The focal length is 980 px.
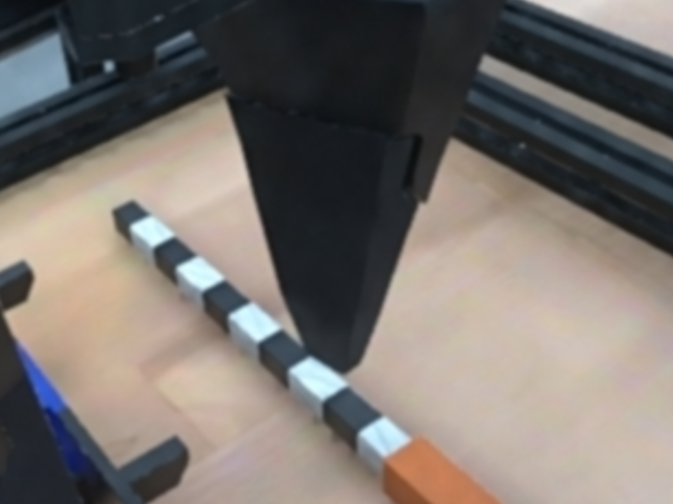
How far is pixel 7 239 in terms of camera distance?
34.9cm

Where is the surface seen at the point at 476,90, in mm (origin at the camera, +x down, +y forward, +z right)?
(-61, 388, 52)

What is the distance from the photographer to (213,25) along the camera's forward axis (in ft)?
0.52

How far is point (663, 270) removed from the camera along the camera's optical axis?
0.33m

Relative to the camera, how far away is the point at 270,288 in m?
0.33

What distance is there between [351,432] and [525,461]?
0.05 m

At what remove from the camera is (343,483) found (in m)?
0.27

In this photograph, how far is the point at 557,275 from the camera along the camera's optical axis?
331 millimetres

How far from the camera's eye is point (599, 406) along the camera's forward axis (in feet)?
0.95

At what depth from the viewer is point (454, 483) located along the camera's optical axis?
250 millimetres

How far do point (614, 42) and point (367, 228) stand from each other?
284 millimetres

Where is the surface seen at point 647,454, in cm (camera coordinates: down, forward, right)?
(5.4, 27.6, 8.1)

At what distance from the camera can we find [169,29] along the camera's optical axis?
98 mm

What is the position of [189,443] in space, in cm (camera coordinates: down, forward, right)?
(5.5, 27.7, -4.2)

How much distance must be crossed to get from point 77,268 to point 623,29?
262 millimetres
